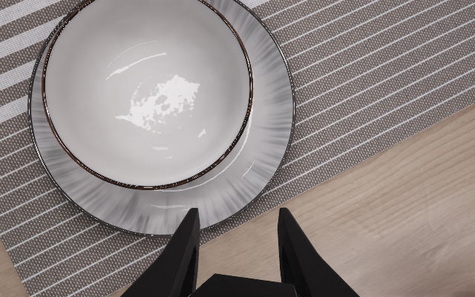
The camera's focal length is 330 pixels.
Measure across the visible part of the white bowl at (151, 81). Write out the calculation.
Real size ≈ 11.6 cm
Edge pixels: (41, 95), (253, 95)
Size in pixels = 253 - 41 = 212 px
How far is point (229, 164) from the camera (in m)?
0.251
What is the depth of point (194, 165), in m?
0.210
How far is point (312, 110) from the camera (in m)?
0.267
